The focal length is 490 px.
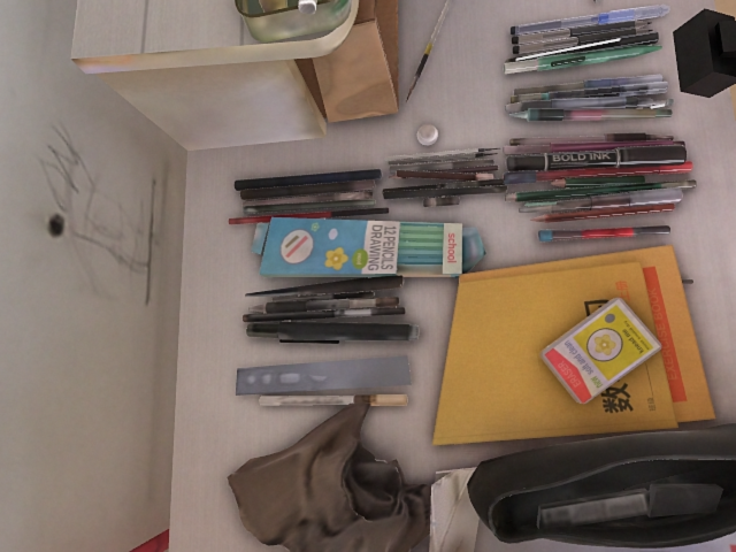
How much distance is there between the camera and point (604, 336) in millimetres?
384

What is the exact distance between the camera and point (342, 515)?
36.8 centimetres

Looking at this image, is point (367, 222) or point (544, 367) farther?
point (367, 222)

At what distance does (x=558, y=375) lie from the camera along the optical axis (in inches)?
15.13

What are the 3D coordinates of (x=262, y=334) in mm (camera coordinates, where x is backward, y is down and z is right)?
(-446, 52, -95)

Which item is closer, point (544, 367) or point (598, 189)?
point (544, 367)

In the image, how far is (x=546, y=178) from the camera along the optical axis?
436mm

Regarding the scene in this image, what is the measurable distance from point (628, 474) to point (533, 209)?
0.720ft

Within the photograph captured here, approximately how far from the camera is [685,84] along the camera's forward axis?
0.305m

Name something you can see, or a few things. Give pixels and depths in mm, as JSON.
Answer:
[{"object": "thick black marker", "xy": [595, 158], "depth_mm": 425}, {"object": "black pencil case", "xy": [564, 489], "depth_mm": 358}, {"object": "grey-blue ruler stencil", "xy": [338, 380], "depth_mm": 435}, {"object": "black pen", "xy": [312, 314], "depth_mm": 446}]

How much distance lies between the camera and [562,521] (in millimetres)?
340

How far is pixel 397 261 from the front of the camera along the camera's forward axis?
434 mm

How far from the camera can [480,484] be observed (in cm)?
37.3

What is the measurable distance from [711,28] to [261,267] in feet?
1.204

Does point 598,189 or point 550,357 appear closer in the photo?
point 550,357

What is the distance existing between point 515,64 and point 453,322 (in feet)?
0.800

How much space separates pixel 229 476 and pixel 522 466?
0.241 m

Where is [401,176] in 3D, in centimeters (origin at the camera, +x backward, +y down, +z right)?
(-44.9, -9.0, 3.1)
